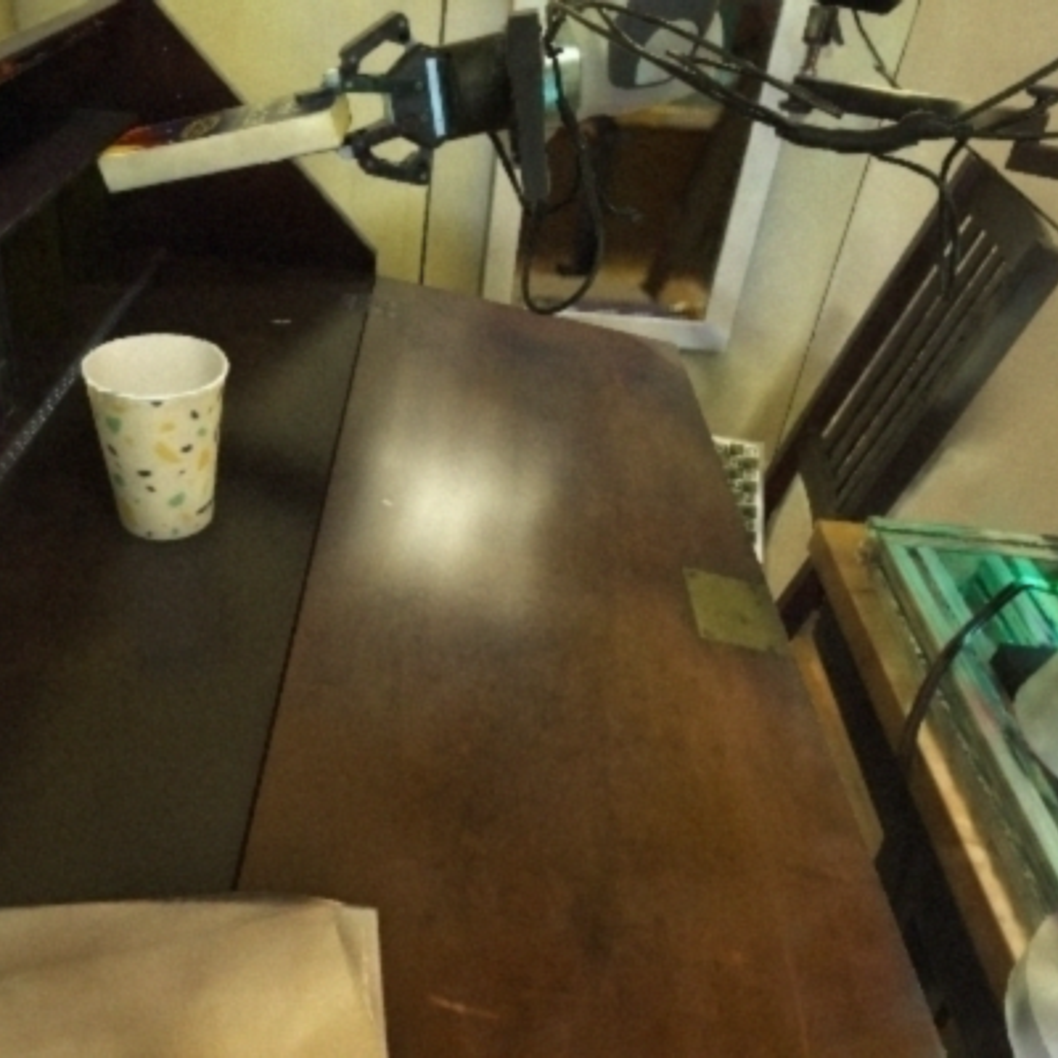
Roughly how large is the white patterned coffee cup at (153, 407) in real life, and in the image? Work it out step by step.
Real span ≈ 13.2 cm
Endpoints: (153, 333), (153, 538)
Apparent span = 538 - 333 = 205 px
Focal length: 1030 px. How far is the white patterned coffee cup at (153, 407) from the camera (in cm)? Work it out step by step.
Distance = focal length × real span / apparent span = 1030 × 13.2 / 205 = 66.3 cm
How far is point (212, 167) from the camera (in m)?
0.819
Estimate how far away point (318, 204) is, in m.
1.050
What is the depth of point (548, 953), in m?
0.468
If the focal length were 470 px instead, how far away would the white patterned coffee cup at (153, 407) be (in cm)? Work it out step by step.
Distance = focal length × real span / apparent span = 470 × 13.2 / 205 = 30.3 cm
